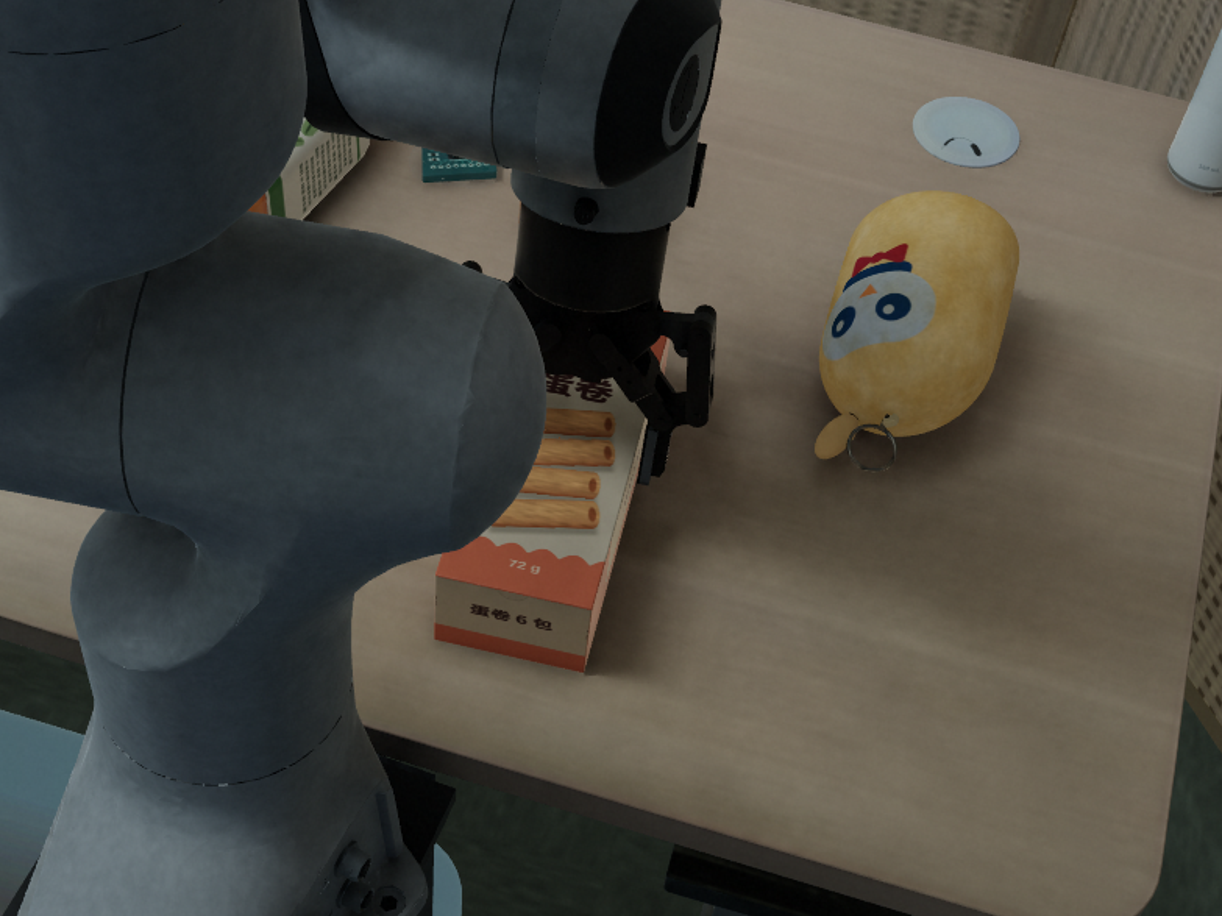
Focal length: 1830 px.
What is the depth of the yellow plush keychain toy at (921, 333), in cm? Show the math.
True size ≈ 10.0 cm
Edge pixels: (828, 309), (997, 354)
Size in the image = sqrt((997 - 828)^2 + (354 - 309)^2) = 175 px
Depth = focal length * true size / size in the image = 1830 * 10.0 / 175 = 104.6 cm
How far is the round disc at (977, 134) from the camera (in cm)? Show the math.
True size ≈ 7.4 cm
Edge pixels: (913, 119), (1019, 145)
Size in the image = sqrt((1019 - 913)^2 + (145 - 119)^2) = 109 px
Depth = focal length * true size / size in the image = 1830 * 7.4 / 109 = 124.2 cm
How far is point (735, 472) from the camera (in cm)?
106.4
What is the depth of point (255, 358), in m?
0.576
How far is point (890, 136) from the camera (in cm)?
125.7
